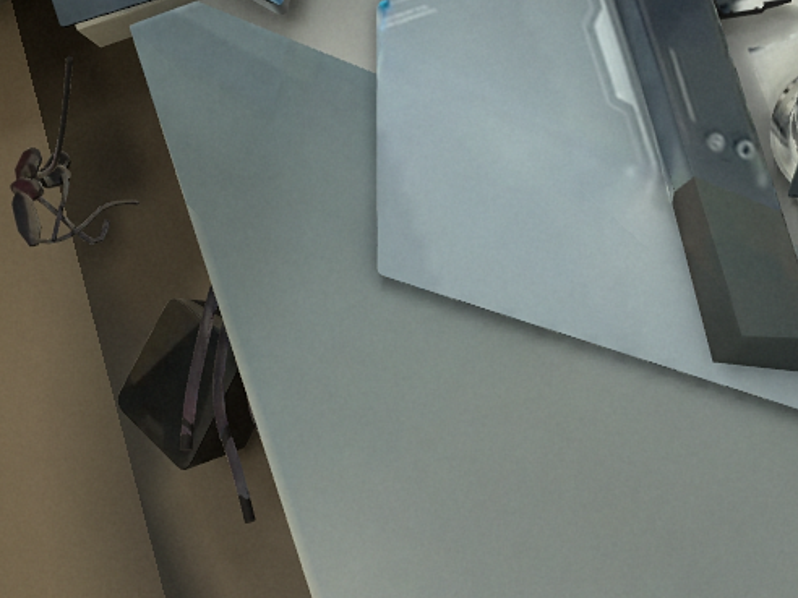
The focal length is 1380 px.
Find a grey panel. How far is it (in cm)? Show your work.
Location: (654, 180)
Opposite edges: (377, 267), (760, 145)
Apparent span = √((760 - 377)² + (267 - 145)²) = 402 px
True span ≈ 19.6 cm
Distance = focal length · true span / apparent span = 1380 · 19.6 / 402 = 67.3 cm
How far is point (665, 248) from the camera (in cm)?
67.6
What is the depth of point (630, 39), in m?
0.69
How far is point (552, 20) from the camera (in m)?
0.69
